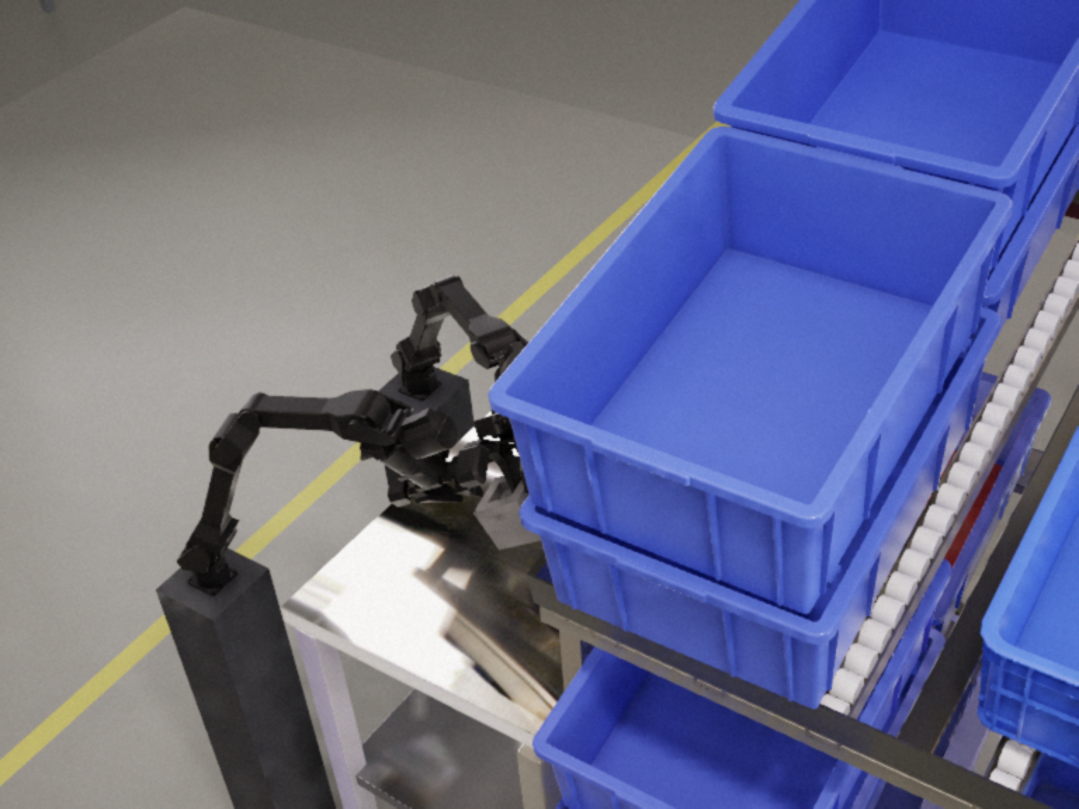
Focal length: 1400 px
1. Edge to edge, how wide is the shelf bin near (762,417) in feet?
1.2 ft
